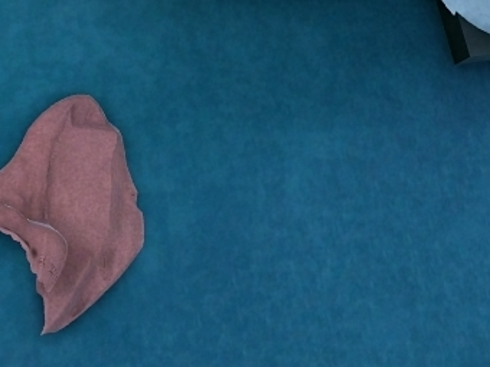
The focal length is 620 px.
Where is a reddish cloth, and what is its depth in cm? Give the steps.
Position in the image: (69, 187)
Edges: (17, 149), (115, 280)
Apparent size = √((115 − 17)² + (280 − 149)²) = 164 px
True size ≈ 13.5 cm
Distance = focal length × true size ÷ apparent size = 620 × 13.5 ÷ 164 = 51.0 cm
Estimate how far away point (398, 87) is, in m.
0.60
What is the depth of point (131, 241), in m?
0.52
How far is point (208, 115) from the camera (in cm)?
56.0
